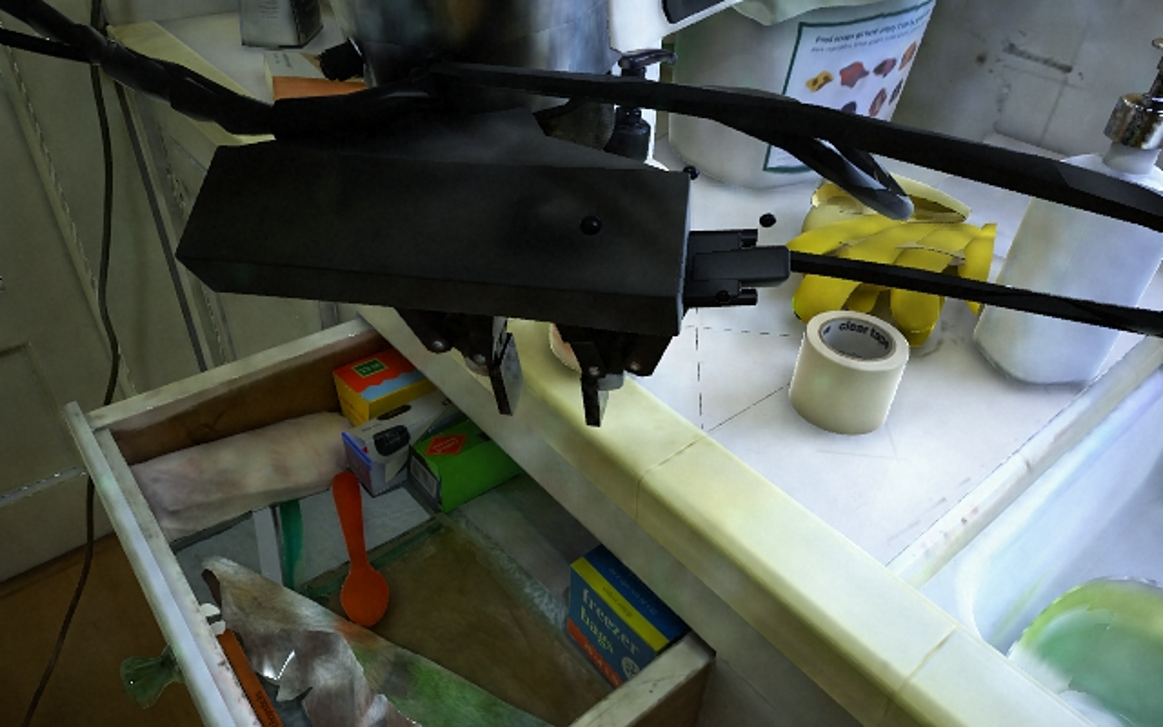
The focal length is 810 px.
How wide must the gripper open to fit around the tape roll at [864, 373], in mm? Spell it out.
Fifty-six millimetres.
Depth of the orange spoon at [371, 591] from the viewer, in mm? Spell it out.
Five hundred seventy-seven millimetres.
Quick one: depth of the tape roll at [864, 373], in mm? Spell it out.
Four hundred thirty-seven millimetres.
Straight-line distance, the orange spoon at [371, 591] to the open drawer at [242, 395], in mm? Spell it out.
Two hundred eight millimetres.
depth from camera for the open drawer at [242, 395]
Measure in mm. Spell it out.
Six hundred sixty-six millimetres.
